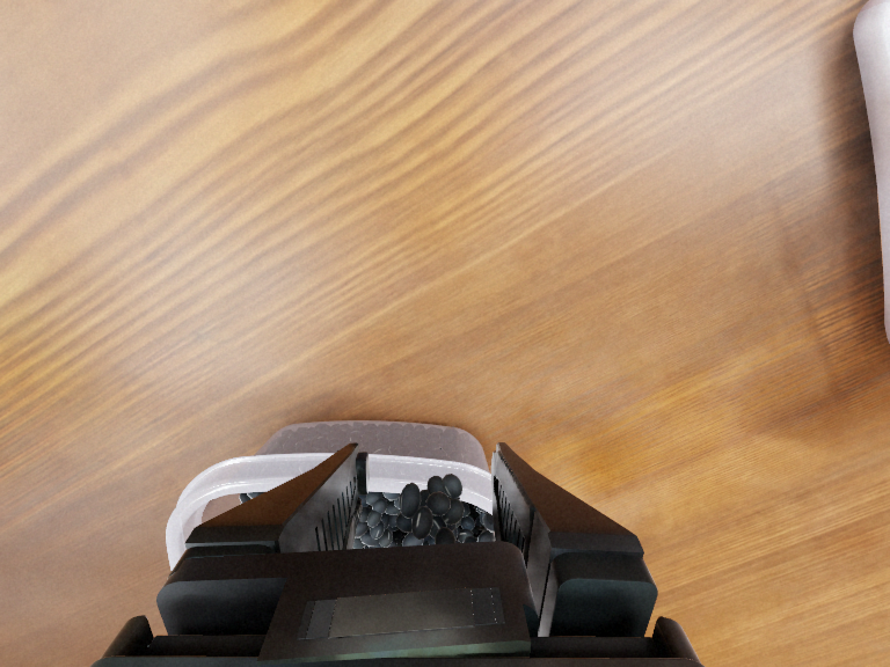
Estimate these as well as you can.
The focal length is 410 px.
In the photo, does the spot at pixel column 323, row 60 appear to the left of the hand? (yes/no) Yes
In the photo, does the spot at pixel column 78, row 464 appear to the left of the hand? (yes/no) Yes
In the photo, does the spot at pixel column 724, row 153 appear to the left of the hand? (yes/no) No
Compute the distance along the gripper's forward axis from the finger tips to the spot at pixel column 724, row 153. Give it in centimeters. 7.5 centimeters
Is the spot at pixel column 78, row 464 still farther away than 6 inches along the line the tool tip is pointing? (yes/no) No
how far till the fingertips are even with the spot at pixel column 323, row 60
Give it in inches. 3.0 inches
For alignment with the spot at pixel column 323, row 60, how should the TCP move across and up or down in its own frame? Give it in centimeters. Left 4.8 centimeters; up 15.4 centimeters
